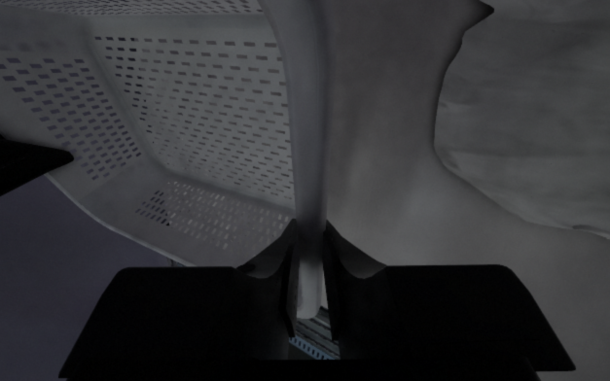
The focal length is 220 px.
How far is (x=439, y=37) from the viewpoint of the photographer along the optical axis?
0.662 ft

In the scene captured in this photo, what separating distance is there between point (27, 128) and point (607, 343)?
0.655 metres

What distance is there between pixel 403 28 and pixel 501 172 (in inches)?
6.44

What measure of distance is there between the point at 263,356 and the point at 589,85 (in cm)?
24.8

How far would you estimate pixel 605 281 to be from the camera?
0.689 ft

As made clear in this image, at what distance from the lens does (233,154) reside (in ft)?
0.861

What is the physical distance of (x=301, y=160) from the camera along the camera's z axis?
8.6cm

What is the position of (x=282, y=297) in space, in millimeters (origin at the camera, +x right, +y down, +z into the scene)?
(-8, 39, 78)

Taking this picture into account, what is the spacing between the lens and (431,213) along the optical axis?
10.24 inches

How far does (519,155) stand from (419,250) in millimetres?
153

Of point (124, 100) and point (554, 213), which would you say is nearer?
point (554, 213)

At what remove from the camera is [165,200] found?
1.035ft

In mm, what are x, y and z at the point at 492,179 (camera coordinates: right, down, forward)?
(170, -10, 194)

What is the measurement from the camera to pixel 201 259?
0.253 m

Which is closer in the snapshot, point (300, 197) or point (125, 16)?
point (300, 197)

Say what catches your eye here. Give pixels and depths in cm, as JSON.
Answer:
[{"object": "white plastic basket", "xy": [298, 68], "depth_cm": 6.4}]

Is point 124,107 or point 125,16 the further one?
point 124,107

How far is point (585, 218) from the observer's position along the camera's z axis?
0.175m
